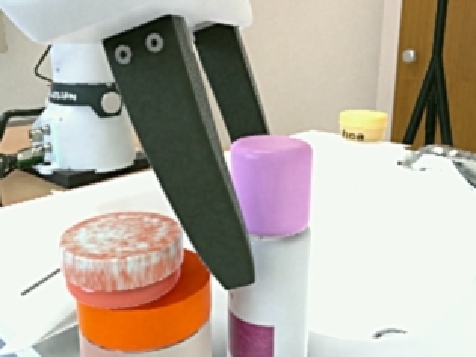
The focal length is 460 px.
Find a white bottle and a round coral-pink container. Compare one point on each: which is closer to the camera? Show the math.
White bottle: pixel (283, 265), depth ≈ 19.6 cm
Round coral-pink container: pixel (120, 260), depth ≈ 16.5 cm
Compare the depths: 16.5 < 19.6
Closer: round coral-pink container
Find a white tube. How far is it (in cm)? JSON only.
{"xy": [59, 321], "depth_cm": 22.9}
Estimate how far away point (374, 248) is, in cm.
64.4
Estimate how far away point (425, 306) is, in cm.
51.5
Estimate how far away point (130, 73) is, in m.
0.140
